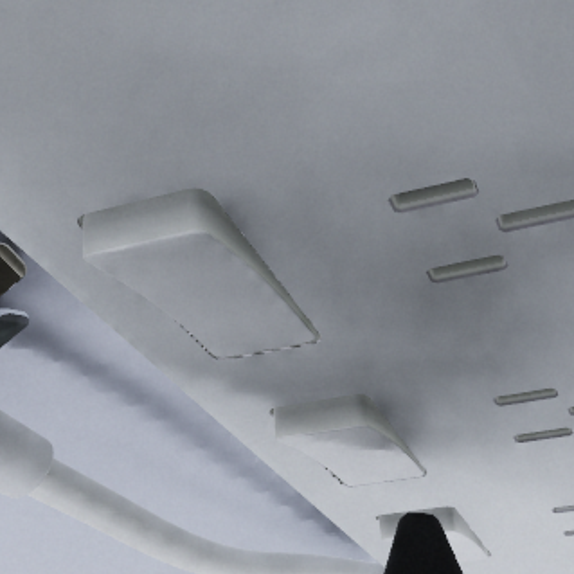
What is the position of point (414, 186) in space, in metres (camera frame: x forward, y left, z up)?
(0.079, -0.012, 0.009)

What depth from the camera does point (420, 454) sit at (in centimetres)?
12.9

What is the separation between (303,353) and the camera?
106 millimetres

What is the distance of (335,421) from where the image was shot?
0.376 ft

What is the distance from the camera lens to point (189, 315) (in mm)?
98

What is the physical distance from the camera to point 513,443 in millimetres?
125

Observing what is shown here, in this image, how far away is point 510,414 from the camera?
0.117 metres

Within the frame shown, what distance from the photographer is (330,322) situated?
99 millimetres

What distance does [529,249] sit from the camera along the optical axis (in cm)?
8.6

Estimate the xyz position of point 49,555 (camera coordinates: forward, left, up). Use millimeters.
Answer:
(258, 65, -74)

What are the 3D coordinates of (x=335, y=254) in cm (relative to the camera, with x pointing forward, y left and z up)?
(8.8, -0.5, 0.3)

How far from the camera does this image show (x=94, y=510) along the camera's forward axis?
157mm
